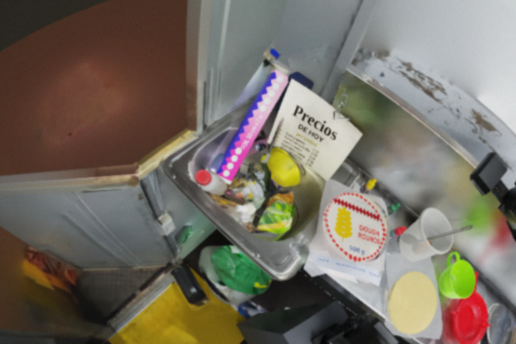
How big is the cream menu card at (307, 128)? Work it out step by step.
Real span ≈ 20.5 cm
Endpoints: (278, 109), (348, 154)
Span in pixels = sqrt((348 - 278)^2 + (154 - 109)^2) = 83 px
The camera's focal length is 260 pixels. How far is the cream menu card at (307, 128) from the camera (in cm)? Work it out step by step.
Distance from the camera = focal length * real span / span in pixels = 260 * 20.5 / 83 = 64.2 cm
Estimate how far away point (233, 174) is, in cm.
69.9
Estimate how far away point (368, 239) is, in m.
0.495
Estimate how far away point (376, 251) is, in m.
0.484
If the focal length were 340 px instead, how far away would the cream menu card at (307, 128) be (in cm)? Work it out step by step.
Distance from the camera = focal length * real span / span in pixels = 340 * 20.5 / 83 = 84.0 cm
